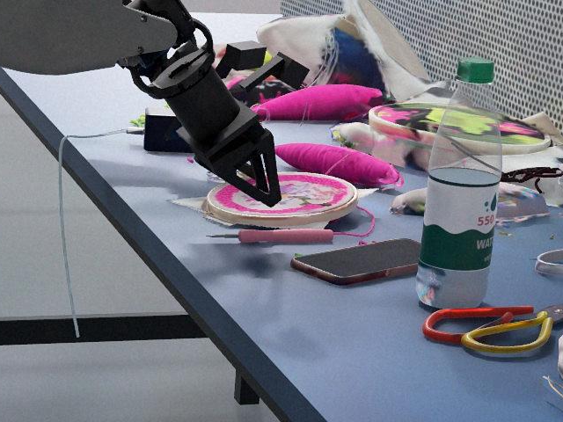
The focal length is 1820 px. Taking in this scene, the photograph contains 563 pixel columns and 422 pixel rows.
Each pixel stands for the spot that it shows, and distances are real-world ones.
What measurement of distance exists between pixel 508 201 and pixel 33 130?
87.5 cm

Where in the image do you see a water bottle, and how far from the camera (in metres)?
[459, 277], 1.651 metres

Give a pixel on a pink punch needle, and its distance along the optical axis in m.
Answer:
(247, 237), 1.838 m

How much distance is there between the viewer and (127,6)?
1.693 m

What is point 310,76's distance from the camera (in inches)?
98.64

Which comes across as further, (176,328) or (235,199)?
(176,328)

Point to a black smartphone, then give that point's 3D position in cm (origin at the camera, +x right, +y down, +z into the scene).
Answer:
(357, 261), at (7.4, 4.9, 177.5)

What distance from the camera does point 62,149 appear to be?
2.279 metres

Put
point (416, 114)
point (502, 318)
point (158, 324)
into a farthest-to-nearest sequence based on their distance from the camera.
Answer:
point (158, 324)
point (416, 114)
point (502, 318)

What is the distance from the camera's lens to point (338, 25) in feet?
8.360

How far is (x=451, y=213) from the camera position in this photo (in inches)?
64.44

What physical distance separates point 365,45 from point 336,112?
0.139 m

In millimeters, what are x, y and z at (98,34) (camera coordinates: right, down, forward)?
(-170, -163, 1687)

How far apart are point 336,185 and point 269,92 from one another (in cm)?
54.4

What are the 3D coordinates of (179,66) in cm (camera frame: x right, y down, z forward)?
(-10.0, -14.2, 178.3)

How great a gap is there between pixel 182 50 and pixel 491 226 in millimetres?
531

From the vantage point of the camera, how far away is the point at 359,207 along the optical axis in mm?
2010

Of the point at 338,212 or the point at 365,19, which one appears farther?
the point at 365,19

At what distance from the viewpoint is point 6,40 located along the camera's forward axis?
5.454 ft

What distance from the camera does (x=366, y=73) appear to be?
2.550 meters
